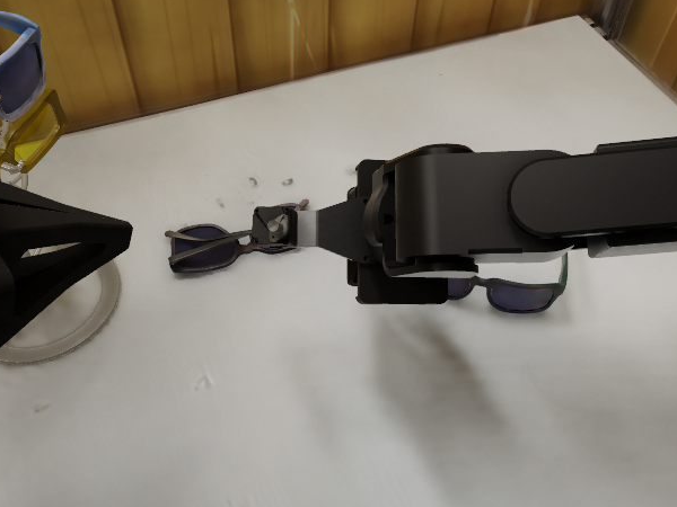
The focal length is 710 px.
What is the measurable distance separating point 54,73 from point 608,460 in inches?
25.43

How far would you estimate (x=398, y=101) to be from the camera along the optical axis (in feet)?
2.758

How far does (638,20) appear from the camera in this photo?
97.8cm

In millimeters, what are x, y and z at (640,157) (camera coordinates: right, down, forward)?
(158, -51, 366)

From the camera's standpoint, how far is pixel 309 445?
563mm

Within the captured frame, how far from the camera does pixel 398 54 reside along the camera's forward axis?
91.1cm

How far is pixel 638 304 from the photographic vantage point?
2.152 ft

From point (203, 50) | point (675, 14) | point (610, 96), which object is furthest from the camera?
point (675, 14)

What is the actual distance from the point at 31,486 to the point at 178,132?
40.7 cm

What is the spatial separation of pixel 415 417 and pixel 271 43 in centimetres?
47.1

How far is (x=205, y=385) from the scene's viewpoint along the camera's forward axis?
0.596m

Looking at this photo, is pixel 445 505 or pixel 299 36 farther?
pixel 299 36

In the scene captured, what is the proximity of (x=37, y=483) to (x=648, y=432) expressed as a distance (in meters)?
0.483

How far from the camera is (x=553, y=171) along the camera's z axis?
37.3cm

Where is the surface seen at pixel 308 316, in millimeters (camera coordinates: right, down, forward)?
(-27, 57, 643)

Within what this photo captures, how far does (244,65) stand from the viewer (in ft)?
2.726
